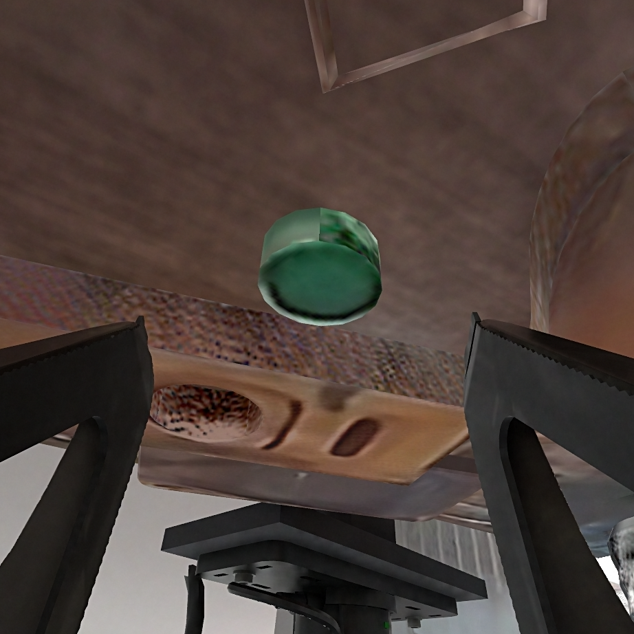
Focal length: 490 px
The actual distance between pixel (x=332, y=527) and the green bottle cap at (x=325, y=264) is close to 20.0 cm.
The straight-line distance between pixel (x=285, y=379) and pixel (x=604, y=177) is 8.3 cm.
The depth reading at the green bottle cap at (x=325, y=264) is 10.5 cm.
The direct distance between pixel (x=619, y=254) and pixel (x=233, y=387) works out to 9.4 cm.
